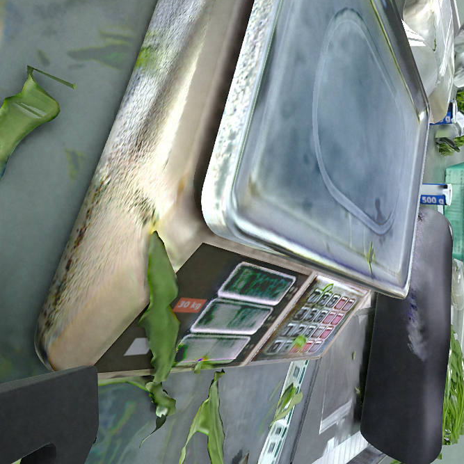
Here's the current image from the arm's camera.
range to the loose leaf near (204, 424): 0.29 m
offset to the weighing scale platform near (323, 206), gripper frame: Right by 0.03 m, up by 0.02 m, forward by 0.16 m
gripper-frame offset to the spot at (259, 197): Left by 0.01 m, up by 0.03 m, forward by 0.10 m
